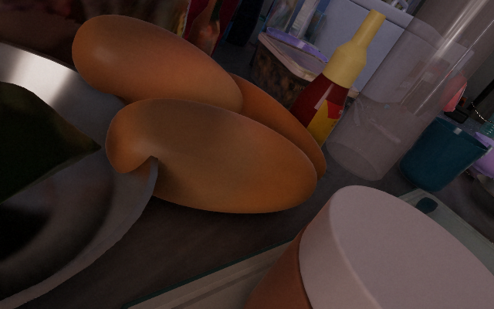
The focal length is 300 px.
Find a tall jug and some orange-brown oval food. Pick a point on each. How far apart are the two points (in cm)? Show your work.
Tall jug: at (441, 65), depth ≈ 31.7 cm
Orange-brown oval food: at (192, 137), depth ≈ 17.7 cm
Difference across the image ≈ 25.3 cm
Depth difference = 31.7 - 17.7 = 14.0 cm
Distance = √(difference across the image² + depth difference²) = √(25.3² + 14.0²) = 28.9 cm
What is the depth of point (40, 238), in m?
0.155
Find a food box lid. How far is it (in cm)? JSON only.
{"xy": [311, 62], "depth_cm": 49.3}
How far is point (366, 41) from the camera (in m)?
0.288
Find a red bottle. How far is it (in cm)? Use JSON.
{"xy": [323, 113], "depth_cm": 31.0}
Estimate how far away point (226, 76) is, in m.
0.249
